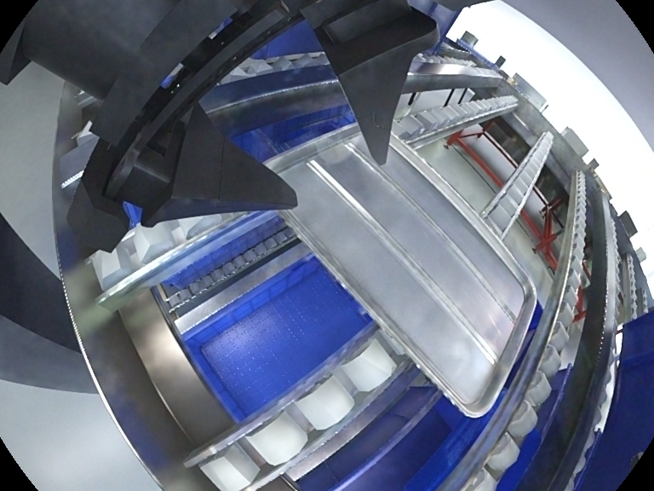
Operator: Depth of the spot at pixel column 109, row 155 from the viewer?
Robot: 2.9 inches
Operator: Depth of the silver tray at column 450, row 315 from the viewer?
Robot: 6.7 inches
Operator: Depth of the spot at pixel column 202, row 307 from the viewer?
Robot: 24.6 inches
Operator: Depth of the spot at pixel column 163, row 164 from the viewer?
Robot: 3.1 inches
